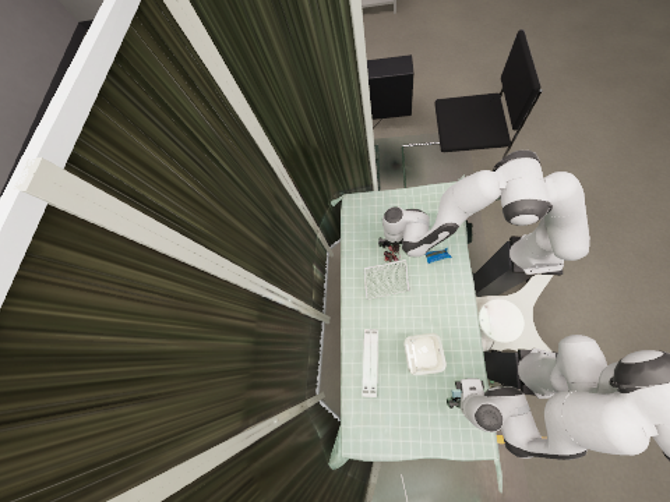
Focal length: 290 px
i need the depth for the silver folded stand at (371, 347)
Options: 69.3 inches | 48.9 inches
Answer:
48.9 inches
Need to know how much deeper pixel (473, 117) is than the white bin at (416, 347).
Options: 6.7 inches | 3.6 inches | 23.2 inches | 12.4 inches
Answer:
23.2 inches
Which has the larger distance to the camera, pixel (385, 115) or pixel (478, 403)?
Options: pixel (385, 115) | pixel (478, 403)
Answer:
pixel (385, 115)
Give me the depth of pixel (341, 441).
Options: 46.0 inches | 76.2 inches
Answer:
46.0 inches
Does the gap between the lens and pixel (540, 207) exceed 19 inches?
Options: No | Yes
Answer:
Yes
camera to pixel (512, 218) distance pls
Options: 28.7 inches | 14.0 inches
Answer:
28.7 inches
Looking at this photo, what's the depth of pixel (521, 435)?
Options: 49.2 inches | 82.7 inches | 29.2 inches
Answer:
29.2 inches
